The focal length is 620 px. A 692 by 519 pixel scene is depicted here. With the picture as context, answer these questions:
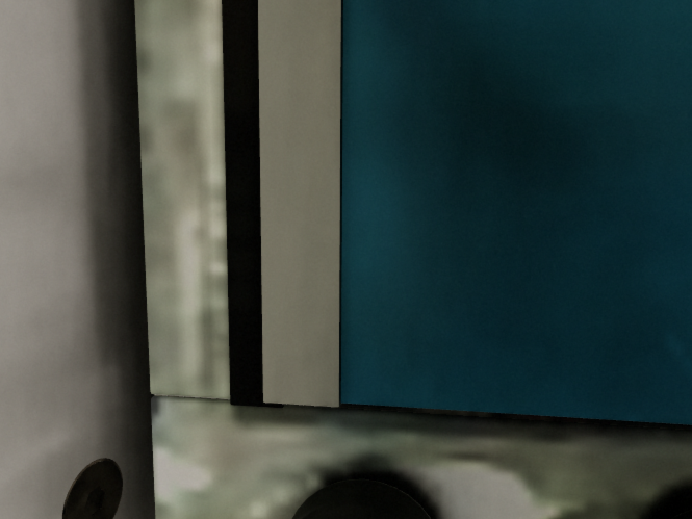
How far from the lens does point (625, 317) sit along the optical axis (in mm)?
122

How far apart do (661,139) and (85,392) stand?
0.464 ft

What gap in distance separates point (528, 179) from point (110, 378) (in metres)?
0.113

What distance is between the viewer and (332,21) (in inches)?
5.14

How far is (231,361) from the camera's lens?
14.9 centimetres

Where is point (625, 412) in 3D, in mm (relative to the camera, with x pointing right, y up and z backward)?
(61, -33, -125)

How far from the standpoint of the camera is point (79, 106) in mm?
152

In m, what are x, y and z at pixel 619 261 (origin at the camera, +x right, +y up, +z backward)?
(0.058, 0.000, -0.121)

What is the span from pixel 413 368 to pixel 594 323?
0.041 meters

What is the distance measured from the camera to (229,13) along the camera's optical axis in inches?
5.46

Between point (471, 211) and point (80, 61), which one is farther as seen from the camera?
point (80, 61)

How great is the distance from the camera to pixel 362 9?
0.426 ft

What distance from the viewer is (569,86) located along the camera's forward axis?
0.394ft

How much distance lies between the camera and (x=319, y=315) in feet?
0.457

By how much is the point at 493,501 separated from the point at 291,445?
0.049m

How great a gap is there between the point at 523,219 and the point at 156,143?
8.3cm

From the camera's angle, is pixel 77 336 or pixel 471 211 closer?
pixel 471 211

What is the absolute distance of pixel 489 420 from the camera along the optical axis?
13.4 cm

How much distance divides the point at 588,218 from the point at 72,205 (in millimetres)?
114

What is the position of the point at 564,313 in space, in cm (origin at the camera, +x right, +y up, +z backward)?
(4.7, -1.2, -12.6)
